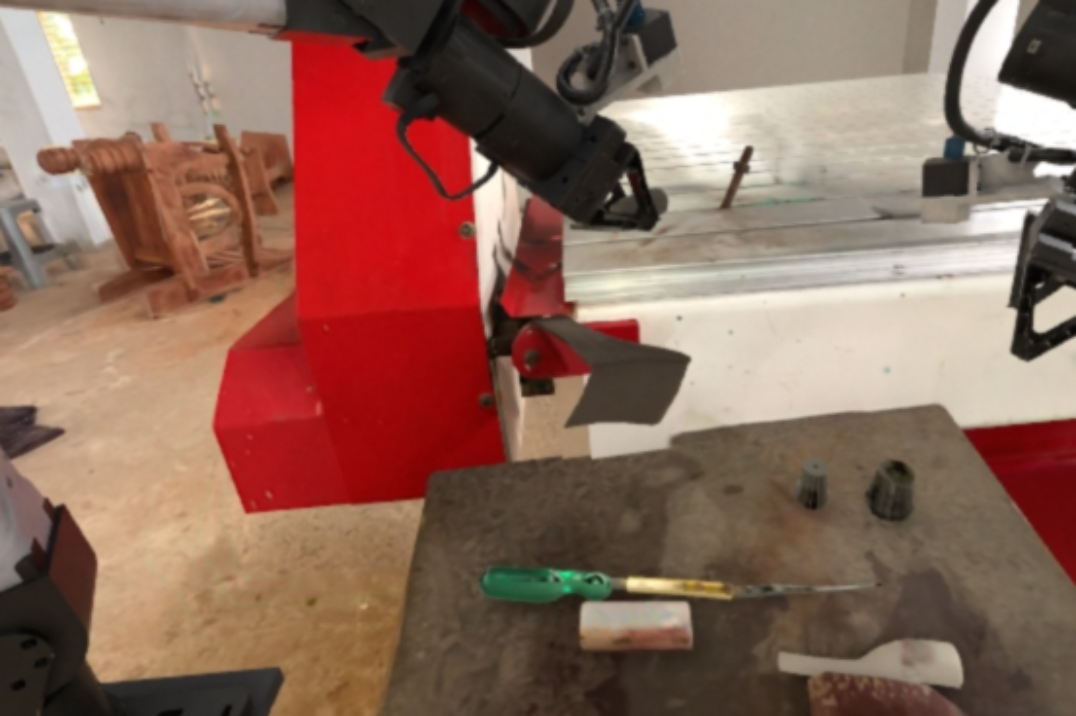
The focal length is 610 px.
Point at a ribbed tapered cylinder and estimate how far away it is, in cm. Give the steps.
Position in the image: (896, 491)
Edge pixels: (889, 459), (889, 521)
Apparent span = 521 - 459 = 62 px
Actual span ≈ 6.0 cm
Distance from the camera = focal length × actual span / apparent span = 610 × 6.0 / 62 = 59.0 cm
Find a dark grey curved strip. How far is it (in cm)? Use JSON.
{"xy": [652, 378], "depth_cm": 53.8}
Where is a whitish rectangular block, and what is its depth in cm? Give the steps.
Position in the image: (611, 617)
Edge pixels: (579, 626), (690, 626)
Apparent span = 690 - 579 = 111 px
Actual span ≈ 9.4 cm
Distance from the camera = focal length × actual span / apparent span = 610 × 9.4 / 111 = 51.7 cm
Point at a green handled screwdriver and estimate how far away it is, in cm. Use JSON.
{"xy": [520, 578], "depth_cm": 56.6}
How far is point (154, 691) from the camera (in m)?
0.402
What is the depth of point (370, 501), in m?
0.755
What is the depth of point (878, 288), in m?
0.653
